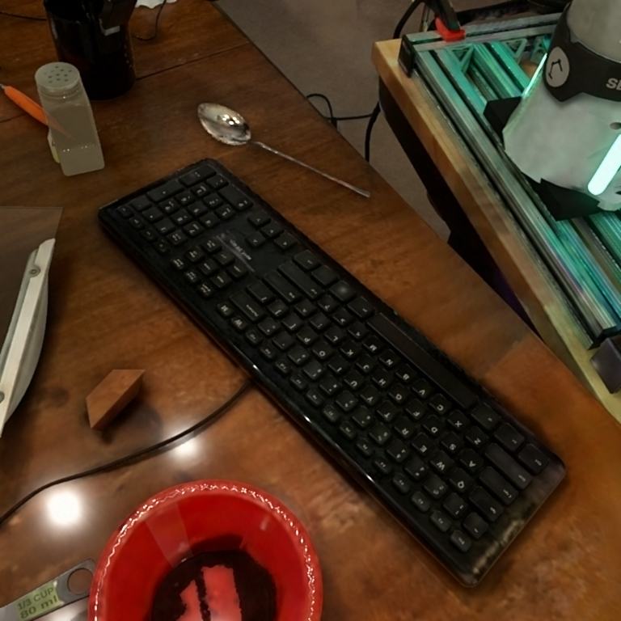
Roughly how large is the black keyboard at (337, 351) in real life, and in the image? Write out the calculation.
True size ≈ 45.0 cm
Endpoints: (161, 178), (520, 531)
Apparent size = sqrt((520 - 161)^2 + (531 - 178)^2) = 503 px
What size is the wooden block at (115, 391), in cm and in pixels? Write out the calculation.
True size ≈ 5.4 cm
Endpoints: (89, 418), (138, 369)
Apparent size = sqrt((138 - 89)^2 + (418 - 369)^2) = 69 px
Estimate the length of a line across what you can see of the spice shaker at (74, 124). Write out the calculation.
True size ≈ 4.2 cm
Endpoints: (49, 130), (93, 120)
Apparent size = sqrt((93 - 49)^2 + (130 - 120)^2) = 45 px
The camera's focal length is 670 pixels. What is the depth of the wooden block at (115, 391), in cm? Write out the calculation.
Depth = focal length * true size / apparent size = 670 * 5.4 / 69 = 52.4 cm
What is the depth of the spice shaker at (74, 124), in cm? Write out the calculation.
Depth = focal length * true size / apparent size = 670 * 4.2 / 45 = 62.5 cm
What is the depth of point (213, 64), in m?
0.812
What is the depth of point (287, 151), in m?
0.734
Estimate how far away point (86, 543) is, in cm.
48.2
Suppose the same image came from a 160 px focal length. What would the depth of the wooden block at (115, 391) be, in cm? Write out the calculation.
Depth = focal length * true size / apparent size = 160 * 5.4 / 69 = 12.5 cm
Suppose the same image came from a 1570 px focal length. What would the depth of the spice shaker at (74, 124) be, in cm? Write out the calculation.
Depth = focal length * true size / apparent size = 1570 * 4.2 / 45 = 146.5 cm
